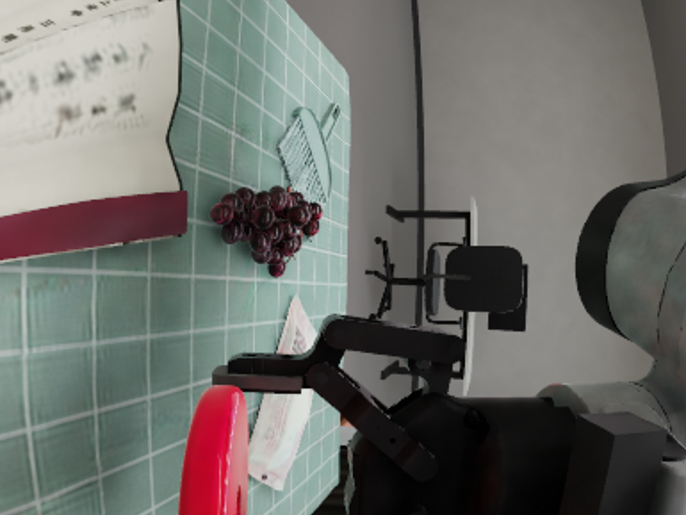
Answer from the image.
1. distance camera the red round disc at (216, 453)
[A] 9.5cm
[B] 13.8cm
B
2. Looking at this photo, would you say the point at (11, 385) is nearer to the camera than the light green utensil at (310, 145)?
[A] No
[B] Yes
B
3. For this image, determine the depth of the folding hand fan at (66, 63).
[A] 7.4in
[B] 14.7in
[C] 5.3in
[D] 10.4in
A
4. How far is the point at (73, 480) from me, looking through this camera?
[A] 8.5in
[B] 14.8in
A
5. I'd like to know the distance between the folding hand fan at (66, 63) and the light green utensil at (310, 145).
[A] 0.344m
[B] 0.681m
A
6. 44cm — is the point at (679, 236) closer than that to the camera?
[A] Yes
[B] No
A
